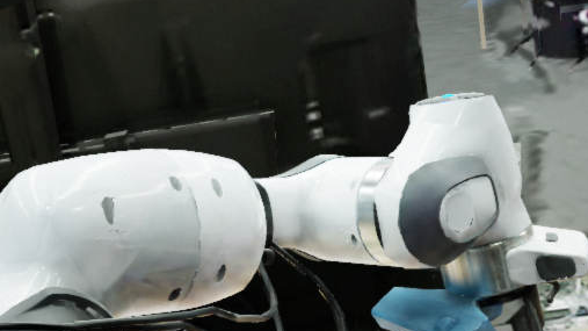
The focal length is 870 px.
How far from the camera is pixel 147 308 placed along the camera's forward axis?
547mm

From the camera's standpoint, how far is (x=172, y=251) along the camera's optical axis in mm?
532

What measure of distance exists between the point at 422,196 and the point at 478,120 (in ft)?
0.34

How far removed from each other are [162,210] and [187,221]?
0.02m

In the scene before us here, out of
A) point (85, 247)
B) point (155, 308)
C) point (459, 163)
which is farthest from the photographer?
point (459, 163)

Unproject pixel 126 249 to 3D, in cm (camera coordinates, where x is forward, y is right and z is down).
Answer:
(51.2, -9.9, 5.0)

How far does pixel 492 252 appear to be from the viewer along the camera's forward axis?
784mm

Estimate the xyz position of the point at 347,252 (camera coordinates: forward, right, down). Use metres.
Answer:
(0.766, 0.046, 0.076)

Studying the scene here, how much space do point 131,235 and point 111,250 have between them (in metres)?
0.01

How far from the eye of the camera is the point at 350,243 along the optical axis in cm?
75.3

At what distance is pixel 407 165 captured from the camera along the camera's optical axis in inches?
28.57

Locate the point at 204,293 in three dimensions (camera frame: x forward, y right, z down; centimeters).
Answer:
(56.6, -5.8, 8.3)

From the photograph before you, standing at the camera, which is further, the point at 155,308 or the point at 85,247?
the point at 155,308

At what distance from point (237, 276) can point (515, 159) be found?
328 mm

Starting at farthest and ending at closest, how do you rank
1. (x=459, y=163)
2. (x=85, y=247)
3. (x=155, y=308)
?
1. (x=459, y=163)
2. (x=155, y=308)
3. (x=85, y=247)

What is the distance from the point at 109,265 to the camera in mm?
507

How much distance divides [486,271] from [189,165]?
0.34 meters

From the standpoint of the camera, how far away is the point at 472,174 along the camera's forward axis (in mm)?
729

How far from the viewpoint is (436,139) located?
2.455ft

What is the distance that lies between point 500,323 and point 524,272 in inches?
2.12

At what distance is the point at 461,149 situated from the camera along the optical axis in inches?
29.54

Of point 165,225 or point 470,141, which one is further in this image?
point 470,141

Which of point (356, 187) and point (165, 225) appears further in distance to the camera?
point (356, 187)
